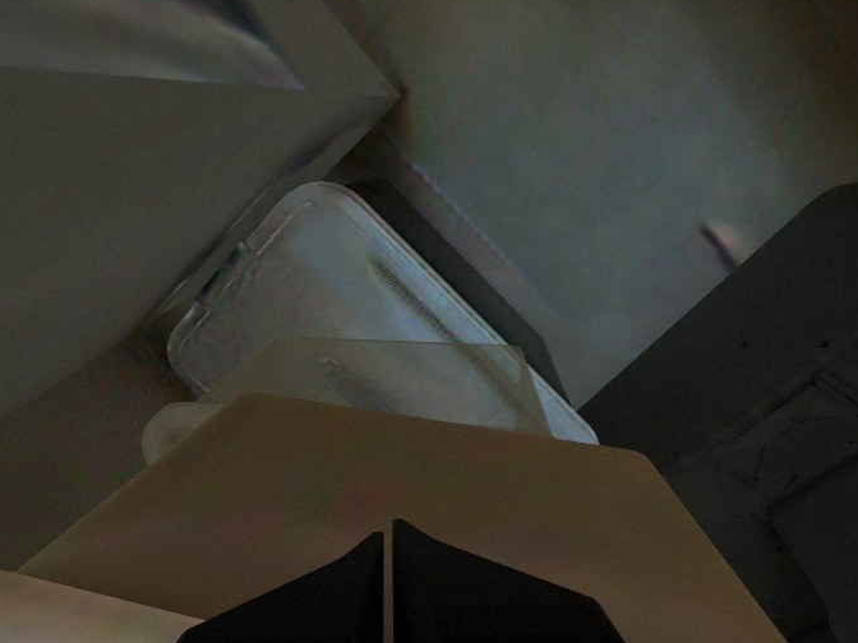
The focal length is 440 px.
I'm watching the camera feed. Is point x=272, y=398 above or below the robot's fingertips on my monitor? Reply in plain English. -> In the frame, point x=272, y=398 is above the robot's fingertips.
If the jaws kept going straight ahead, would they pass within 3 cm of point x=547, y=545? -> Nope.
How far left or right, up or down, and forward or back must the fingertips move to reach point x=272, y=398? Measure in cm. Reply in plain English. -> Getting the fingertips onto point x=272, y=398 requires moving 6.2 cm to the left, 1.0 cm up and 12.1 cm forward.
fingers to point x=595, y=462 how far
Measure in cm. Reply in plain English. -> The distance separating point x=595, y=462 from the fingertips is 12.7 cm.
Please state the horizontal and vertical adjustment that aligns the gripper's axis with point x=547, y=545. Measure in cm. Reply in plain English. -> To center point x=547, y=545 on the tool axis, the gripper moves 5.5 cm to the right and 1.9 cm down.
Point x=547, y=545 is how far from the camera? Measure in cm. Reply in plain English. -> From the lens, point x=547, y=545 is about 15.0 cm away.
